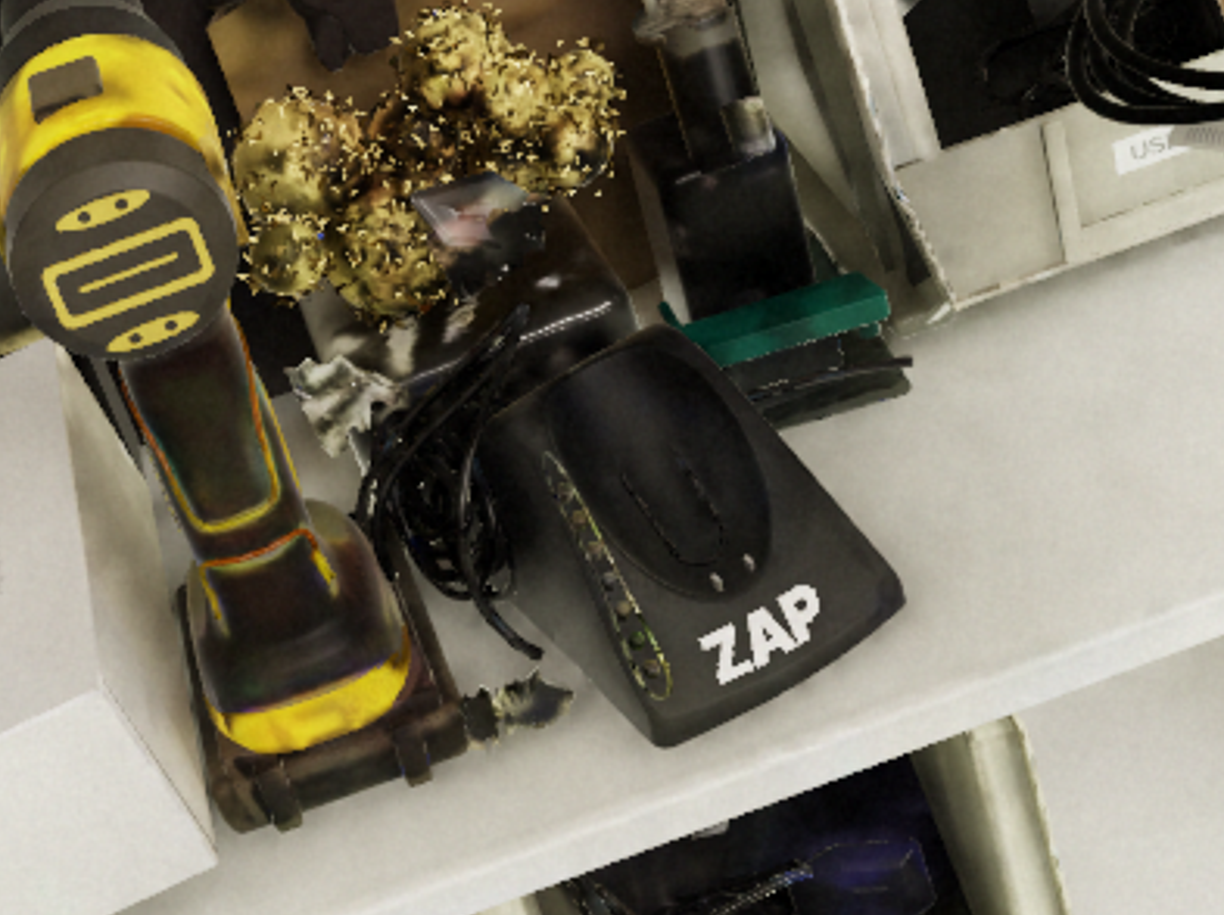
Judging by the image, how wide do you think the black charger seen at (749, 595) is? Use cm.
Somewhere near 11.2 cm.
